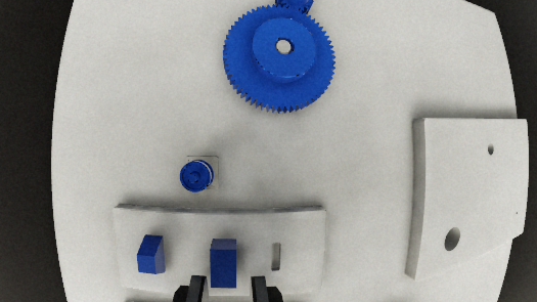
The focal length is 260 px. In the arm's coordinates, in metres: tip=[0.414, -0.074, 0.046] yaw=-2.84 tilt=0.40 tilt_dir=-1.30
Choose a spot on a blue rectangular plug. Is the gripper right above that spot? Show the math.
Blue rectangular plug: pixel (224, 254)
Spot straight below the gripper: (229, 280)
Error right in the image ≈ -0.002 m
Error up in the image ≈ 0.024 m
Image right, in the arm's axes = (cos(yaw), sin(yaw)) = (cos(-2.84), sin(-2.84)) = (-0.955, -0.297)
Image up, in the arm's axes = (-sin(yaw), cos(yaw)) = (0.297, -0.955)
Move = error right * image right + error up * image up = -0.002 * (-0.955, -0.297) + 0.024 * (0.297, -0.955) = (0.009, -0.022) m
Goal = tip + move = (0.414, -0.074) + (0.009, -0.022) = (0.423, -0.096) m
Length of the move = sqrt(0.009^2 + (-0.022)^2) = 0.024 m
Lined up (within 0.02 m)? 0.024 >= 0.02, so no
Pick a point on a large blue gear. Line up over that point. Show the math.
Large blue gear: pixel (286, 90)
Spot straight below the gripper: (229, 280)
Error right in the image ≈ 0.031 m
Error up in the image ≈ 0.102 m
Image right, in the arm's axes = (cos(yaw), sin(yaw)) = (cos(-2.84), sin(-2.84)) = (-0.955, -0.297)
Image up, in the arm's axes = (-sin(yaw), cos(yaw)) = (0.297, -0.955)
Move = error right * image right + error up * image up = 0.031 * (-0.955, -0.297) + 0.102 * (0.297, -0.955) = (0.001, -0.107) m
Goal = tip + move = (0.414, -0.074) + (0.001, -0.107) = (0.415, -0.181) m
Length of the move = sqrt(0.001^2 + (-0.107)^2) = 0.107 m
Lined up already (within 0.02 m)? 0.107 >= 0.02, so no
